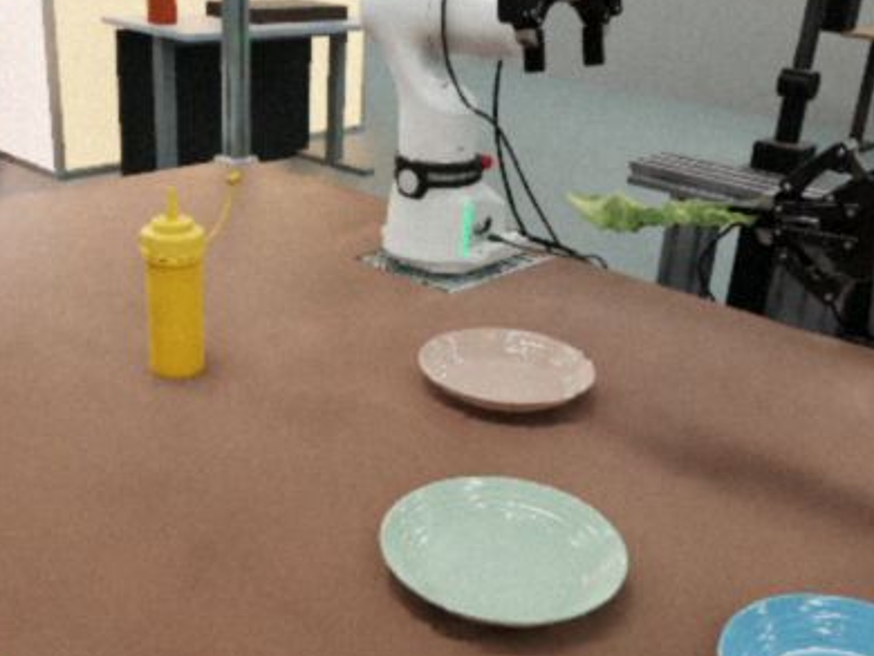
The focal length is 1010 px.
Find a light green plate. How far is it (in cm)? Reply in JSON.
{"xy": [518, 540], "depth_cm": 85.1}
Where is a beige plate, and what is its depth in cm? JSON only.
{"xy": [532, 359], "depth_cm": 119.3}
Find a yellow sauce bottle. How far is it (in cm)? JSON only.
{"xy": [171, 283], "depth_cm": 105.6}
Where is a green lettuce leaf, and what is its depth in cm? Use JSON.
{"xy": [619, 211], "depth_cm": 88.0}
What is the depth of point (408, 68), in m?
1.366
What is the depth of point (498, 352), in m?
1.203
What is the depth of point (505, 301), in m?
1.385
